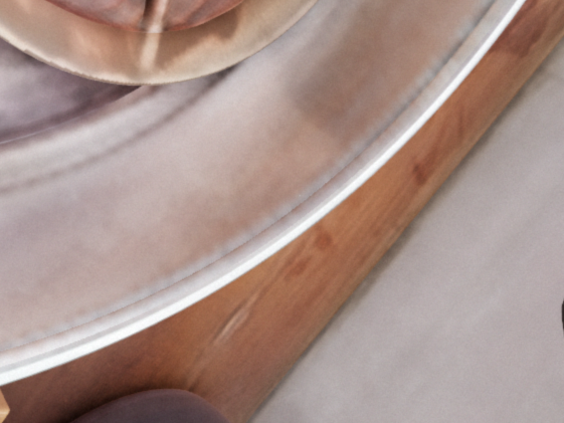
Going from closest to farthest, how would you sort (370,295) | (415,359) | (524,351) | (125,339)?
1. (125,339)
2. (524,351)
3. (415,359)
4. (370,295)

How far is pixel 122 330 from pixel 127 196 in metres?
0.06

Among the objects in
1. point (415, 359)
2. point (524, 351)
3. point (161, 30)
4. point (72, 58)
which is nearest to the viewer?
point (72, 58)

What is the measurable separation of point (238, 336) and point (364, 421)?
107mm

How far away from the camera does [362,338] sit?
415mm

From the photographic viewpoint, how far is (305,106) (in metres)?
0.21

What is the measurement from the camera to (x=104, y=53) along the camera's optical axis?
7.04 inches

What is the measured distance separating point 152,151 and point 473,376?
260 millimetres

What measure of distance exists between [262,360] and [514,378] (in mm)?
157

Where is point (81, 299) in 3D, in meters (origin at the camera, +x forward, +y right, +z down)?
(0.160, -0.055, 0.024)

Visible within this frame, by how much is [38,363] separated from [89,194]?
2.75 inches

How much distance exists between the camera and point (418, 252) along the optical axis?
0.42 metres

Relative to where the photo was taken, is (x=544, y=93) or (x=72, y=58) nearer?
(x=72, y=58)

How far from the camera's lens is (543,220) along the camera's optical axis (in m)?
0.38

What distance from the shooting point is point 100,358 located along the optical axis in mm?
294

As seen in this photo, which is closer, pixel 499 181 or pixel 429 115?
pixel 429 115

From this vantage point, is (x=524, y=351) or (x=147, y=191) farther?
(x=524, y=351)

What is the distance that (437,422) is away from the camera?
37.3 centimetres

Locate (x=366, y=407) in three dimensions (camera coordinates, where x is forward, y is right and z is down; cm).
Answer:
(39.7, 5.6, 13.1)

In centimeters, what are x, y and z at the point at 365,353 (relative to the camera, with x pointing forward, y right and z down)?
(41.0, 5.7, 9.8)

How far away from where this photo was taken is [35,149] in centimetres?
20.0

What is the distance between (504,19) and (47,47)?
0.444 feet

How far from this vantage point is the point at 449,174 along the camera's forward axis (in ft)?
1.39
